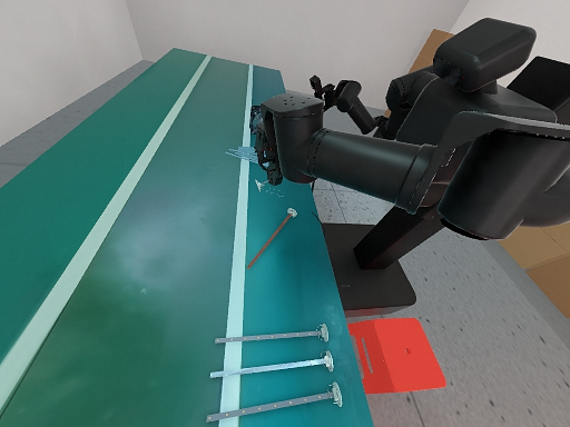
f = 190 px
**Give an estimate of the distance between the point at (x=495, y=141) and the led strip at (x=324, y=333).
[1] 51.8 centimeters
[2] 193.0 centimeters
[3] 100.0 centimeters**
1

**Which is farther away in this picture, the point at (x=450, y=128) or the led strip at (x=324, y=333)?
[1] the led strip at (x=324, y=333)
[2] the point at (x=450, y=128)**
1

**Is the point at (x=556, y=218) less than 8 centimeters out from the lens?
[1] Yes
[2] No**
2

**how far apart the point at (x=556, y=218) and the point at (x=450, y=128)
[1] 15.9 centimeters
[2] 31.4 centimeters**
1

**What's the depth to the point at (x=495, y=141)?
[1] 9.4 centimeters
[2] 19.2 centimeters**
2

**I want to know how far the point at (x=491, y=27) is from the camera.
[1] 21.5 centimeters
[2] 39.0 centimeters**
2

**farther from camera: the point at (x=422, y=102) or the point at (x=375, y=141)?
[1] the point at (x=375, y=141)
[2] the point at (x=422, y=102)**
2

